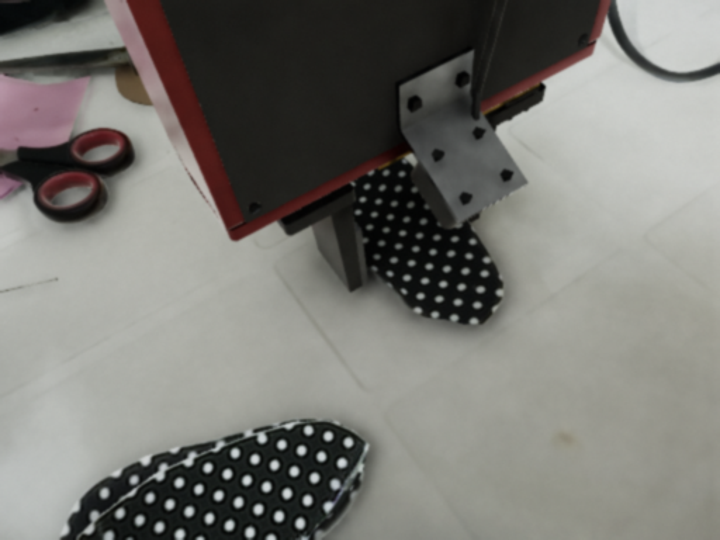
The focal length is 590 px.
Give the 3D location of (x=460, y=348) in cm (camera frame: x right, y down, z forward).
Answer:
(4.1, 3.2, 24.2)

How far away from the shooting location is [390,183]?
0.283 m

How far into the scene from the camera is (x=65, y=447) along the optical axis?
9.06 inches

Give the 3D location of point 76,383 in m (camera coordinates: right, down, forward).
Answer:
(-0.119, 0.047, 0.246)

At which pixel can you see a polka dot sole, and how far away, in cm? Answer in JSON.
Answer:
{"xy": [82, 516], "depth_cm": 21.2}

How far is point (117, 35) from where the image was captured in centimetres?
38.6

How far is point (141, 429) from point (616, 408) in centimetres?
18.4

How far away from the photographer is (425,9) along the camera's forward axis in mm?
156

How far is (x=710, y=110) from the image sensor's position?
0.996ft

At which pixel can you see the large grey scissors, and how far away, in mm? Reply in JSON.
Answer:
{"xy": [62, 59], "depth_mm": 360}

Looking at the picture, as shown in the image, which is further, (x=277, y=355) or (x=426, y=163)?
(x=277, y=355)

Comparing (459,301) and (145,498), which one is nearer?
(145,498)

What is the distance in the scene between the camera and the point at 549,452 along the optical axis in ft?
0.707

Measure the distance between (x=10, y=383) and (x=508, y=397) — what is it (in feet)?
0.677

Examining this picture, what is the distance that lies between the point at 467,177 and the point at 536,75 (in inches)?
2.12

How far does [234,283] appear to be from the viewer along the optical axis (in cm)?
26.8

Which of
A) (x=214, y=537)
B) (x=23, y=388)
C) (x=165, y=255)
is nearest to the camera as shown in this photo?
(x=214, y=537)

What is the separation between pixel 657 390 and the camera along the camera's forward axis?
0.738ft

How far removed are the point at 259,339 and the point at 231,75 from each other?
5.37 inches
